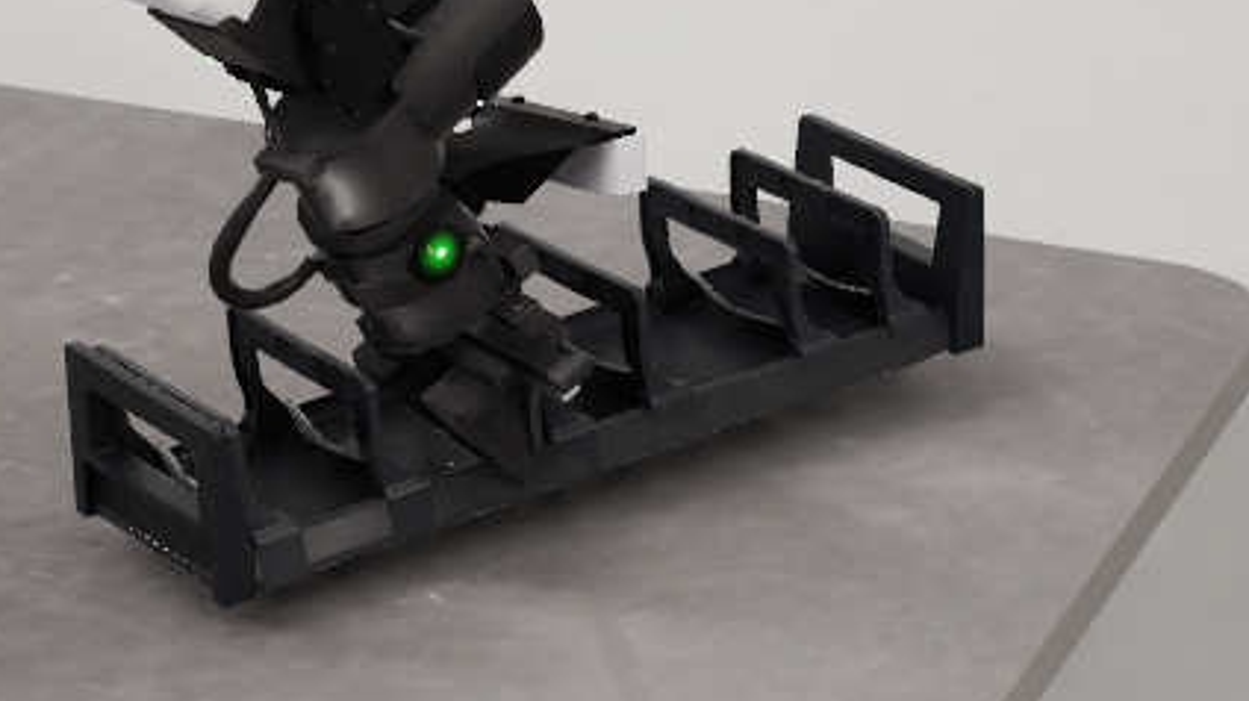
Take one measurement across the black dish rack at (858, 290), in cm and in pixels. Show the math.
True size ≈ 41.6 cm
Opposite edges: (77, 497), (983, 216)
Size in pixels = √((983 - 77)² + (497 - 216)²) = 949 px
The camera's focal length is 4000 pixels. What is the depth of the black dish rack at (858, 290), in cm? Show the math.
Depth = focal length × true size / size in pixels = 4000 × 41.6 / 949 = 175.3 cm
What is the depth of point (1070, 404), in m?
1.79
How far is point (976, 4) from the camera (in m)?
1.98
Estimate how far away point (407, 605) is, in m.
1.61
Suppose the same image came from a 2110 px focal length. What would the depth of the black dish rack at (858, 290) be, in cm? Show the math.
Depth = focal length × true size / size in pixels = 2110 × 41.6 / 949 = 92.5 cm
